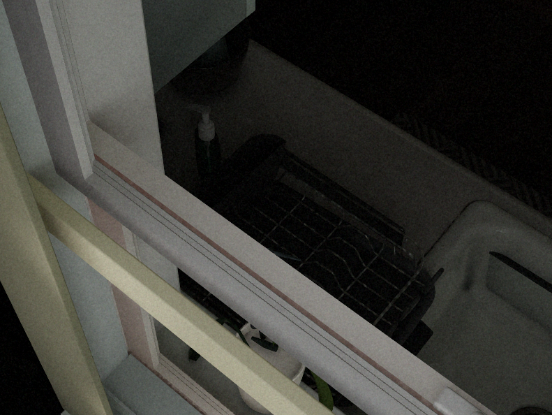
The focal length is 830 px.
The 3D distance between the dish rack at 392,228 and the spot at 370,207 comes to 0.05 m.
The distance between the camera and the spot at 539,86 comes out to 2.90 m.
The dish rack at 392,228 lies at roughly 1.36 m from the camera.
